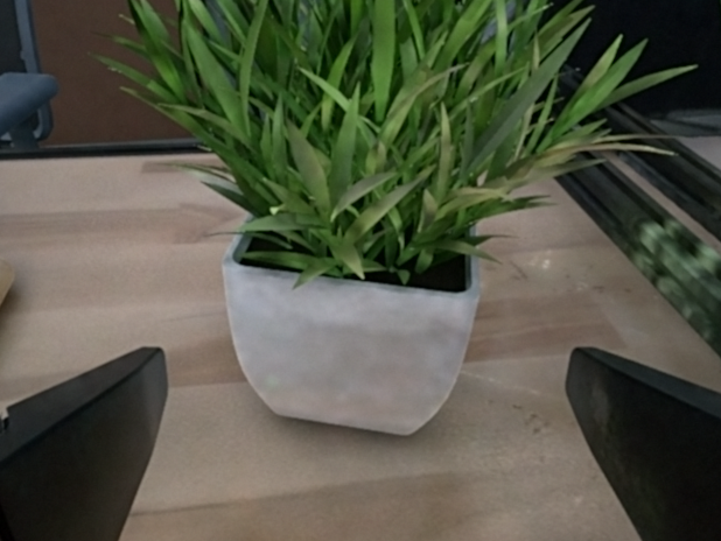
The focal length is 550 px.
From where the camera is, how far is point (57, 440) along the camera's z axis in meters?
0.067

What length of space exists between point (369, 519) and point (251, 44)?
0.419 feet

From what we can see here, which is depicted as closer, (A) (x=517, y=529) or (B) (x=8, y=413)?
(B) (x=8, y=413)

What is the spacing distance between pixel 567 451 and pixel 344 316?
0.093m

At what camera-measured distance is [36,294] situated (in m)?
0.224

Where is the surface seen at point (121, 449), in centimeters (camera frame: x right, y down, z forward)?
(-3.8, 2.8, 8.4)

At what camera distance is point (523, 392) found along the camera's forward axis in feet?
0.649

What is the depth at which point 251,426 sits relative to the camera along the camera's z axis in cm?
17.8

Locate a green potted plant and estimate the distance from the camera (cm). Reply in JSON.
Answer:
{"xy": [321, 282], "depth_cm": 13.4}

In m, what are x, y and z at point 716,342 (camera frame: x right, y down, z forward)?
(0.136, 0.028, 0.216)

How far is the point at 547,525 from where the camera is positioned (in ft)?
0.519

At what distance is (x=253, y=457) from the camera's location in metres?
0.169

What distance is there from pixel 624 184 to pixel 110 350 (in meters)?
0.253

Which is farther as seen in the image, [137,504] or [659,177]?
[659,177]

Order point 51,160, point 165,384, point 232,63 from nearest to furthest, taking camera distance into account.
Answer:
point 165,384, point 232,63, point 51,160

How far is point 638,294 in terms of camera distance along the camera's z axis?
247mm

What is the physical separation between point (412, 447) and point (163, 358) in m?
0.098

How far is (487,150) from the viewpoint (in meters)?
0.101
